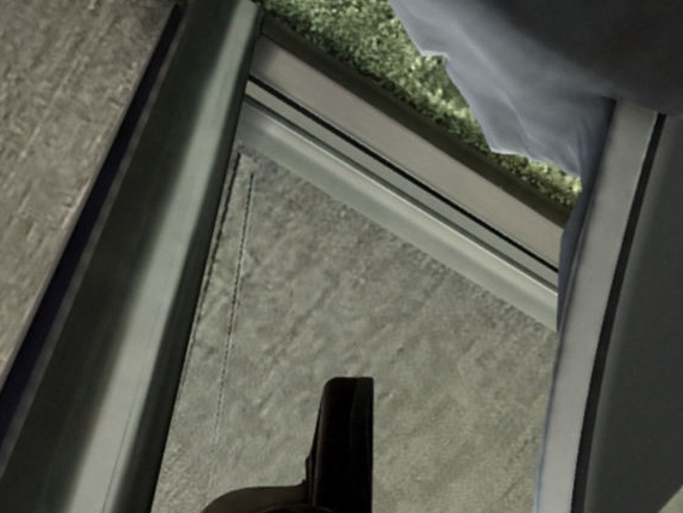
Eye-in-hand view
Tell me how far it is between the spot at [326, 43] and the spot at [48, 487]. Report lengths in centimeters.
Close to 82 centimeters.
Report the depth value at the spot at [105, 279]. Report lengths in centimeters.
Estimated at 76 centimeters.
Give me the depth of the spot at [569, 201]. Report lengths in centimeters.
142 centimeters from the camera.
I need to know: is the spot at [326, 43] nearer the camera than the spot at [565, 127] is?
no
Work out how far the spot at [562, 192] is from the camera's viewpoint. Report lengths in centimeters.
Approximately 142 centimeters.
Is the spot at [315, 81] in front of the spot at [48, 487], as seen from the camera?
no
